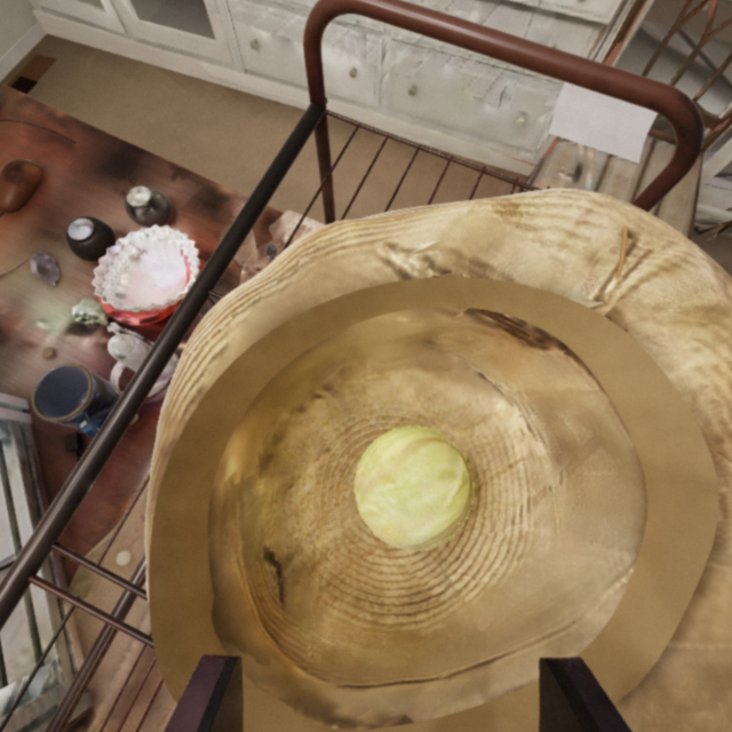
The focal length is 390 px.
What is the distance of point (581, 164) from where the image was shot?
114.6 centimetres

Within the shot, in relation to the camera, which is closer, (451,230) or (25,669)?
(451,230)

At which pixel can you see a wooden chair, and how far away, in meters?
(678, 215), 1.098 meters

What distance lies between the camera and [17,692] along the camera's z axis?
0.431 m

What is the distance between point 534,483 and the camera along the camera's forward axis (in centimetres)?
23.6

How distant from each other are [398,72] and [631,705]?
6.092 ft

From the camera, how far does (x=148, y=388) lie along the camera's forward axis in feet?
0.878

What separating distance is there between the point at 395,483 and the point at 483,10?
160.3 centimetres

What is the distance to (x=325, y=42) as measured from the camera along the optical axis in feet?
4.881

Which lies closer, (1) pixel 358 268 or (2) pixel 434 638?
(1) pixel 358 268

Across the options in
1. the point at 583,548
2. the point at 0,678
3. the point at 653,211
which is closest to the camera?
the point at 583,548

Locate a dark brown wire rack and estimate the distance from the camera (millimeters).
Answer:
(570, 63), 237 millimeters

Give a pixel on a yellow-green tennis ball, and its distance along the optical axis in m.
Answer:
(424,500), 0.184 m

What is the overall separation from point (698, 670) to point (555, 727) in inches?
4.16

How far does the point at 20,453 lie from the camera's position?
0.525 meters

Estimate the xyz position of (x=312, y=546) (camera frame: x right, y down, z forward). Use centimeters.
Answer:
(-3.2, 11.0, 24.1)

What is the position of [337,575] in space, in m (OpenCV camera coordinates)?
(-0.017, 0.125, 0.236)

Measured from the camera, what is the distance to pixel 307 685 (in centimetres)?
17.4

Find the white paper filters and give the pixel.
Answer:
(142,278)

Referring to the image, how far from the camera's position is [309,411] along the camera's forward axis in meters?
0.252

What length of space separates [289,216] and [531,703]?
687 mm
